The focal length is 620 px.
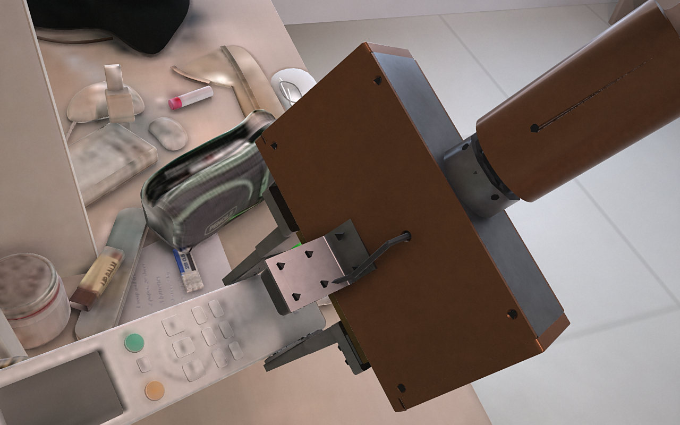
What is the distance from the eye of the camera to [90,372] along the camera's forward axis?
29.5cm

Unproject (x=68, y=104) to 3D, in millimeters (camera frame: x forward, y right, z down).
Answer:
(871, -380, -151)

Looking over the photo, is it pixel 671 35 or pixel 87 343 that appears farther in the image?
pixel 87 343

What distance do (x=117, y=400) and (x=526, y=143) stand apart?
0.723ft

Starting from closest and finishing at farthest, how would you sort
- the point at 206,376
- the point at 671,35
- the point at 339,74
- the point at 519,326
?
the point at 671,35 → the point at 519,326 → the point at 339,74 → the point at 206,376

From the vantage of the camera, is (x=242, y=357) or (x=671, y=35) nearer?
(x=671, y=35)

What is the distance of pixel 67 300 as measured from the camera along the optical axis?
24.97 inches

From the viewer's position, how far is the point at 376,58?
0.924ft

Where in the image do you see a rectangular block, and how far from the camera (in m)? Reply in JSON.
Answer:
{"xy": [125, 151], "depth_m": 0.793}

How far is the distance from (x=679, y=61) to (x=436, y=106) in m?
0.114

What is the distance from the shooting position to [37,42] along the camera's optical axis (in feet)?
1.643

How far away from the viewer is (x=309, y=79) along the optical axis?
3.248 ft

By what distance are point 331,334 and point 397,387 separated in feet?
0.156

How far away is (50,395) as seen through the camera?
0.922 ft

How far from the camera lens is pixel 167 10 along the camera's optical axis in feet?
3.347

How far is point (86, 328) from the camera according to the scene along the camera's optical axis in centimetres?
62.7

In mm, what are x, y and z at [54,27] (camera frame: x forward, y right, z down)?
(988, -453, -294)

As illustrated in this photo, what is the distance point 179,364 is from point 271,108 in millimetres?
646
